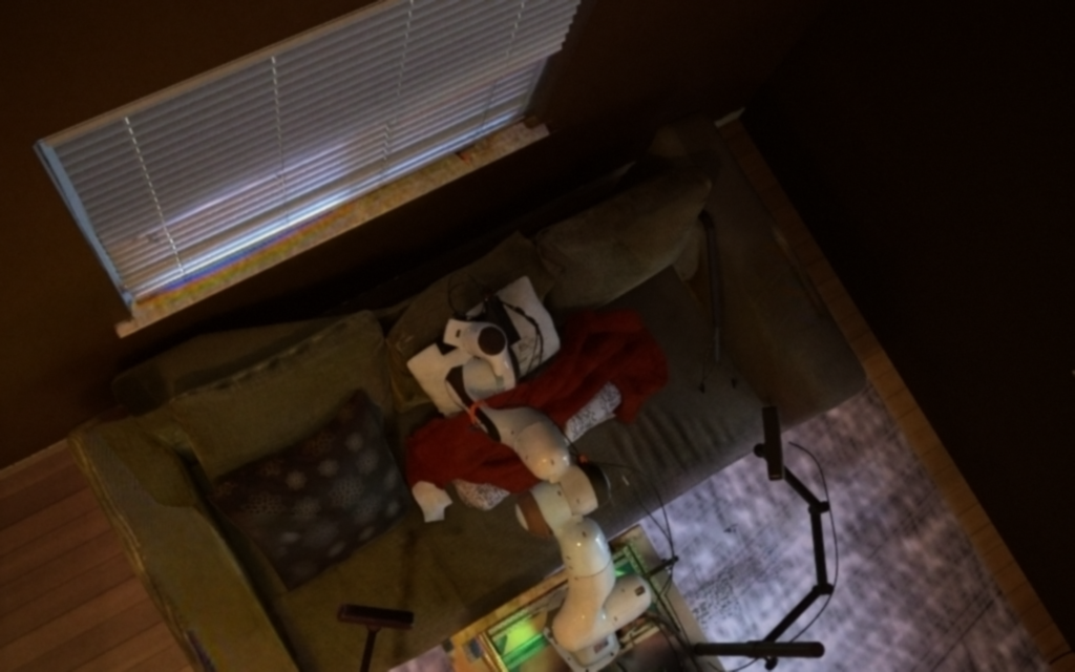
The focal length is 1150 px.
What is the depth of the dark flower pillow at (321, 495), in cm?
310.2
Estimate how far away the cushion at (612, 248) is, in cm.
355.4
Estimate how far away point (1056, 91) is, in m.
3.07
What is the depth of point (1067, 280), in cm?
336.0
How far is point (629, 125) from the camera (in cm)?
381.2
